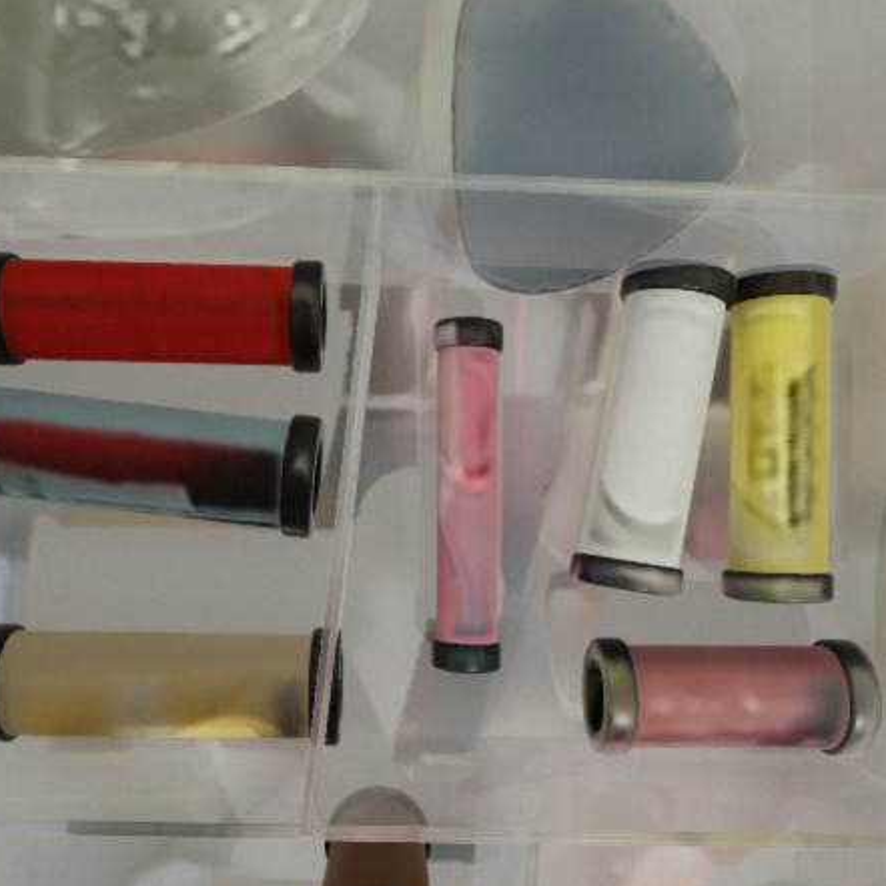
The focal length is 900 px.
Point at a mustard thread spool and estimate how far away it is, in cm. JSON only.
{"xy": [21, 702], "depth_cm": 14.2}
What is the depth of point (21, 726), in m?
0.14
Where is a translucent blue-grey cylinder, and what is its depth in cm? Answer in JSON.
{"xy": [257, 456], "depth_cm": 14.1}
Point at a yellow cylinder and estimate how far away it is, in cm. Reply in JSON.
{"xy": [790, 441], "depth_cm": 14.5}
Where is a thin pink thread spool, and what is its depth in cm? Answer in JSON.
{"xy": [476, 454], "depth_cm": 15.0}
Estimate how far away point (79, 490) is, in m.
0.14
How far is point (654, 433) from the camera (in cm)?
14.4
